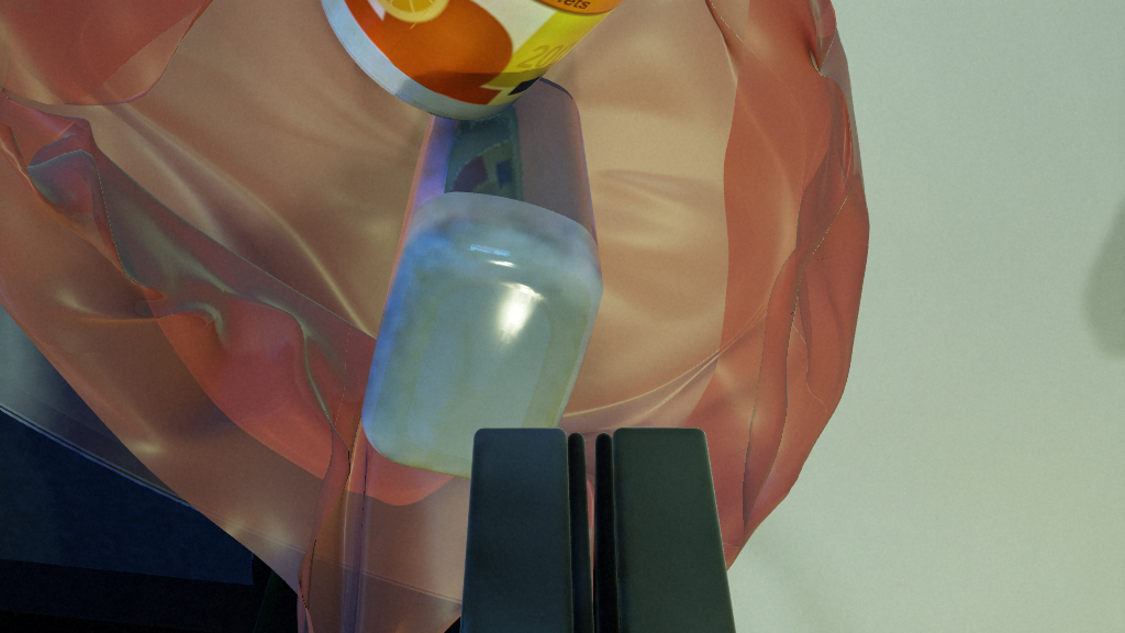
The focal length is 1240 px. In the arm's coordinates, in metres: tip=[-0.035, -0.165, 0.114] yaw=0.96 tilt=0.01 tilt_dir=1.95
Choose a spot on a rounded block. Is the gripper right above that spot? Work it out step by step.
Rounded block: pixel (500, 267)
Where the gripper would land: above the image
Error right in the image ~ -0.013 m
Error up in the image ~ -0.057 m
Image right, in the arm's axes = (cos(yaw), sin(yaw)) = (cos(0.96), sin(0.96)) = (0.574, 0.819)
Image up, in the arm's axes = (-sin(yaw), cos(yaw)) = (-0.819, 0.574)
Move = error right * image right + error up * image up = -0.013 * (0.574, 0.819) + (-0.057) * (-0.819, 0.574) = (0.039, -0.043) m
Target = tip + move = (-0.035, -0.165) + (0.039, -0.043) = (0.004, -0.208) m
Distance to move = sqrt(0.039**2 + (-0.043)**2) = 0.058 m
Lined up (within 0.02 m)? 0.058 >= 0.02, so no
